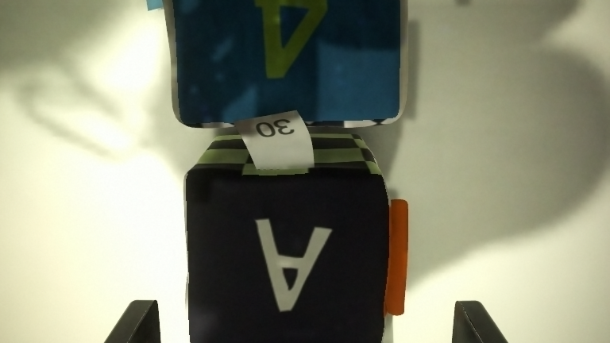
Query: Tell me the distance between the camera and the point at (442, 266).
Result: approx. 269 mm
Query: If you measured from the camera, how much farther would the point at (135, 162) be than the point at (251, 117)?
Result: approx. 87 mm
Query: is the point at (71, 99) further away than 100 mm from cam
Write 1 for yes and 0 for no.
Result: 1
